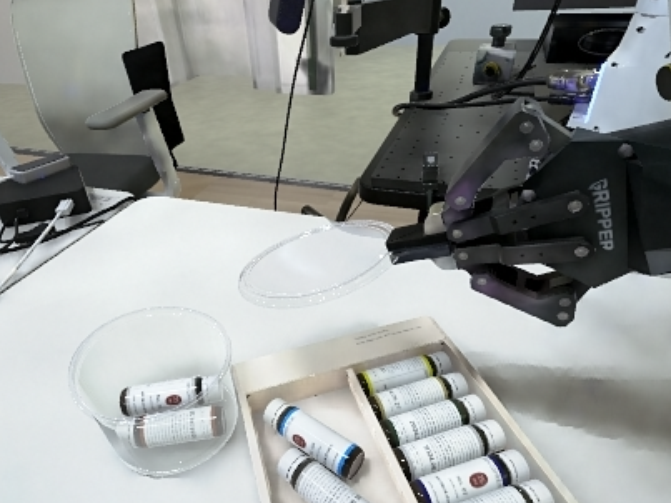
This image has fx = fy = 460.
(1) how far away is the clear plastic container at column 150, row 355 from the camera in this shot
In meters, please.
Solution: 0.372 meters
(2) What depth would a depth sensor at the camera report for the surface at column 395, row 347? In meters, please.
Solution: 0.386 meters
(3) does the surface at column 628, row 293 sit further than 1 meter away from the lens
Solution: no
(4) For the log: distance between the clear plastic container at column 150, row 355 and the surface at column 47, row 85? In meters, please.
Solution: 1.636 meters
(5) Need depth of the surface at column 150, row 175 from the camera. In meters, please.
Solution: 1.566 meters
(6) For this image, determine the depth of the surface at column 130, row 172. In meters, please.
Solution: 1.529 meters
